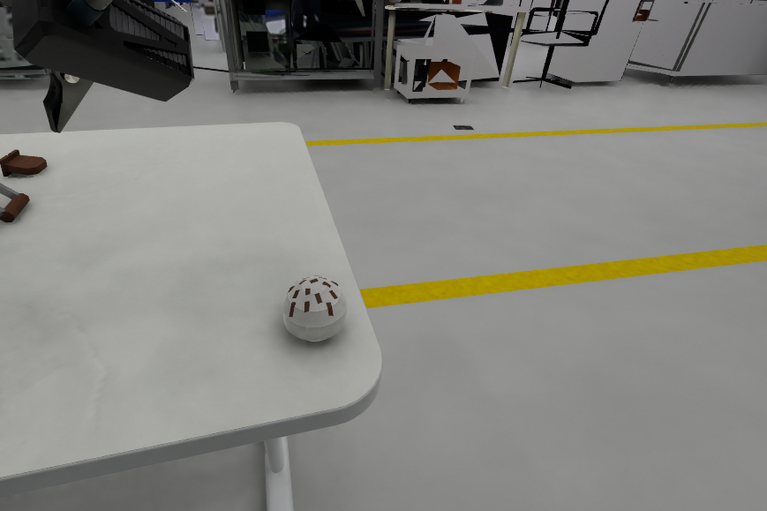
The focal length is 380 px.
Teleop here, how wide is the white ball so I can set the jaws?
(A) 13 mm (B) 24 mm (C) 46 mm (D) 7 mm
C
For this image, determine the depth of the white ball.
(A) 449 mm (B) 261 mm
B
